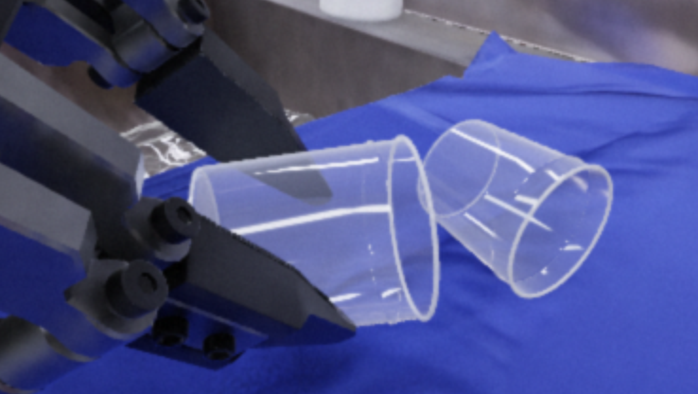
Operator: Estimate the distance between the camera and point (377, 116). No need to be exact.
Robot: Point (377, 116) is at a depth of 11 in.
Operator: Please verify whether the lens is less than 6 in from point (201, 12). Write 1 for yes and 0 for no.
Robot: 1
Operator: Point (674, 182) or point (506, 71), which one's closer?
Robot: Of point (506, 71) and point (674, 182), nearest the camera position is point (674, 182).
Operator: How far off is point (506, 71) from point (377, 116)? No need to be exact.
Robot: The distance separating point (377, 116) and point (506, 71) is roughly 6 in.
